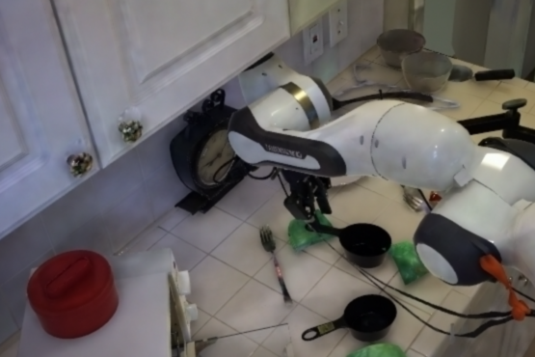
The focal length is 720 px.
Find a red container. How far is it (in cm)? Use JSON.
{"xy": [82, 282], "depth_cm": 103.8}
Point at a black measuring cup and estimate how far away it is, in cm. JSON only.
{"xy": [365, 239], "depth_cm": 142.4}
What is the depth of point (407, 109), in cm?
94.8
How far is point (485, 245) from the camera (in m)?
0.858
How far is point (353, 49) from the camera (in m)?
1.922
